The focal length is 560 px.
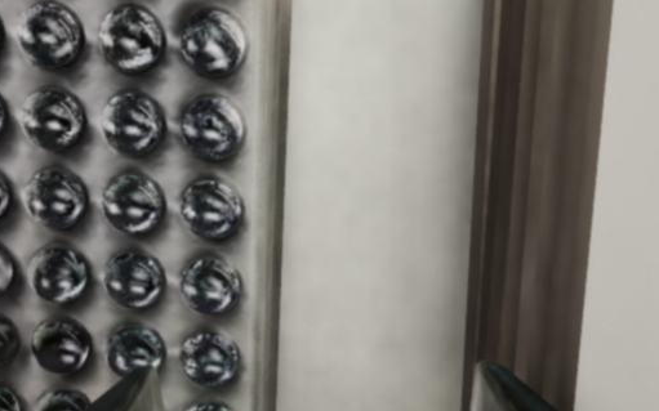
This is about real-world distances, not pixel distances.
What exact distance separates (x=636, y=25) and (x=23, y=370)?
0.166 m

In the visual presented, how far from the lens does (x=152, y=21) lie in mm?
133

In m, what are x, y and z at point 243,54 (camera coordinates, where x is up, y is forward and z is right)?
(0.037, 0.138, -0.021)

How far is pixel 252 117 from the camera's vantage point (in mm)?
138

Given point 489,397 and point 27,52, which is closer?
point 489,397

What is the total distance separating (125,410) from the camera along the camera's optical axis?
7.8 cm

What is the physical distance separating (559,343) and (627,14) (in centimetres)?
5.1

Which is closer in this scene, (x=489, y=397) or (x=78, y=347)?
(x=489, y=397)

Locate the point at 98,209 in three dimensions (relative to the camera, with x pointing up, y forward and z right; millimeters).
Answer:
(-1, 146, -60)

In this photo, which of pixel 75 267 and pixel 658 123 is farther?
pixel 75 267

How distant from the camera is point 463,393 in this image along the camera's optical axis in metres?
0.149

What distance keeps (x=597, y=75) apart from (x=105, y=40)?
108mm

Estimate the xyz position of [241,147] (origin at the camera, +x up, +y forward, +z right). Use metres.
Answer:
(0.015, 0.140, -0.022)

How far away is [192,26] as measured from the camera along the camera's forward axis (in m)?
0.131

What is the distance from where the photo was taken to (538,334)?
9.7 cm

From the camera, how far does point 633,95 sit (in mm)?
80

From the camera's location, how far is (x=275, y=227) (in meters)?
0.150

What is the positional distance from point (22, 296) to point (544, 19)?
144 mm

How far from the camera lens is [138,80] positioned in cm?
13.8

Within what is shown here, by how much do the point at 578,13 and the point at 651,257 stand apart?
0.038m
